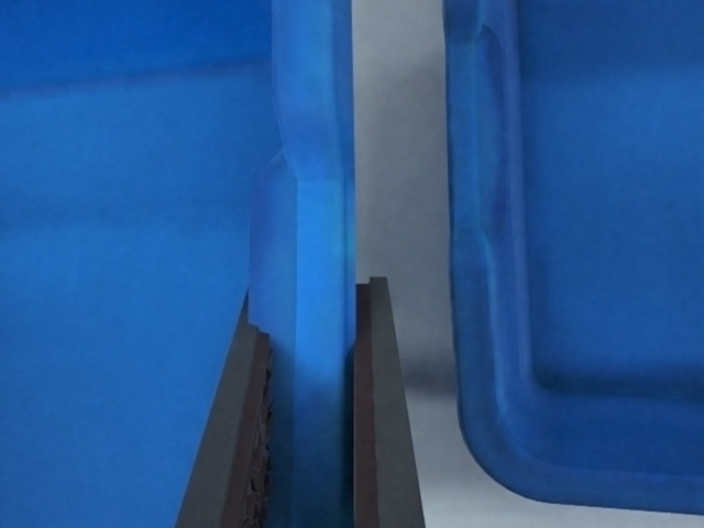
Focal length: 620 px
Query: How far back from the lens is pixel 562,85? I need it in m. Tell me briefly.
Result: The depth of pixel 562,85 is 0.276 m.
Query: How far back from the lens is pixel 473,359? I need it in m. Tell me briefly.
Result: The depth of pixel 473,359 is 0.194 m.
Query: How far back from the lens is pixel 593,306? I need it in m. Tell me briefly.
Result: The depth of pixel 593,306 is 0.262 m.
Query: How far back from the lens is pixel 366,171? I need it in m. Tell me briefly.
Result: The depth of pixel 366,171 is 0.292 m.
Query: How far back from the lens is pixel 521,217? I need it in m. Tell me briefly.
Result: The depth of pixel 521,217 is 0.262 m.
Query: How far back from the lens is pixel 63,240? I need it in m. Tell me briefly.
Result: The depth of pixel 63,240 is 0.201 m.
